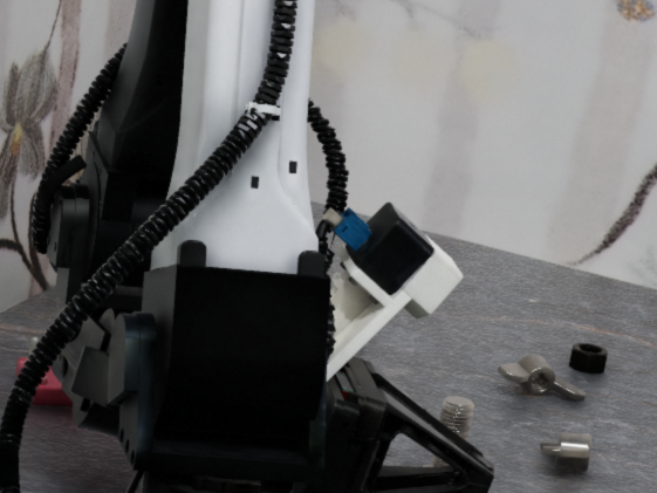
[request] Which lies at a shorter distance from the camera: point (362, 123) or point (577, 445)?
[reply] point (577, 445)
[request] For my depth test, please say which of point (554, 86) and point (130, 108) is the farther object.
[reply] point (554, 86)
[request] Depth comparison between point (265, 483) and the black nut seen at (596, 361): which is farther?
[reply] the black nut seen at (596, 361)
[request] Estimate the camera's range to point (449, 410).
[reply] about 1.71 m
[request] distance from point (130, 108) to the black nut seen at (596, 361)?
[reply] about 0.49 m
